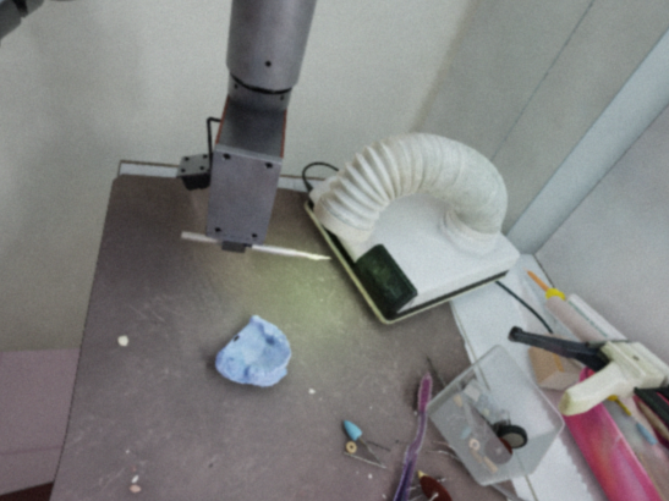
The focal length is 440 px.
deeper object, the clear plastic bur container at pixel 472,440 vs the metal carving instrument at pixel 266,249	the metal carving instrument
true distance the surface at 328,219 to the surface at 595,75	35 cm
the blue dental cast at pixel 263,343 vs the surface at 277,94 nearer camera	the surface at 277,94
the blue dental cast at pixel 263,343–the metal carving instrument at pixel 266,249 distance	9 cm
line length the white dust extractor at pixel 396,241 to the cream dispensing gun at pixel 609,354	25 cm
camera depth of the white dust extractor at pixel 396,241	51 cm
